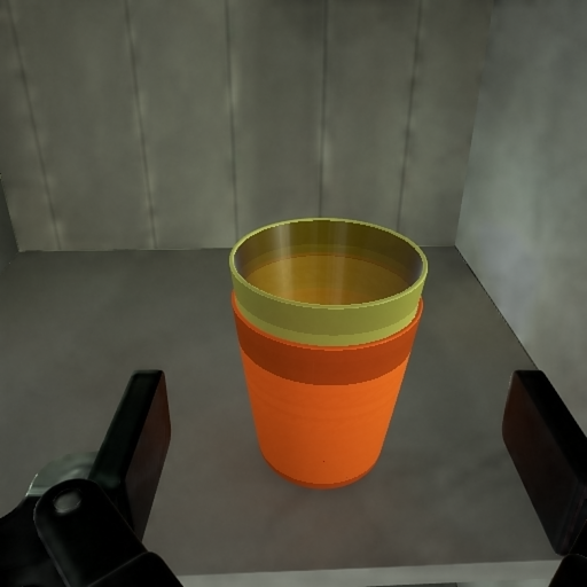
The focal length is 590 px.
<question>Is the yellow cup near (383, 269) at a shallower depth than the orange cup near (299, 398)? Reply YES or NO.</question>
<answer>NO</answer>
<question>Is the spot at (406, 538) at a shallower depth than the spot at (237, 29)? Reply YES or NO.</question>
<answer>YES</answer>
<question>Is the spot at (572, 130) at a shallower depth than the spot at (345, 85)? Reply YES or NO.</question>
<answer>YES</answer>
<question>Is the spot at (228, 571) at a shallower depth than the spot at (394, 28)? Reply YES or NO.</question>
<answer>YES</answer>
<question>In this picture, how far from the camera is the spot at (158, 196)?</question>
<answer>roughly 44.3 cm</answer>
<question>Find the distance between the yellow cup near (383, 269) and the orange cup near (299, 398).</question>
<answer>roughly 7.2 cm</answer>
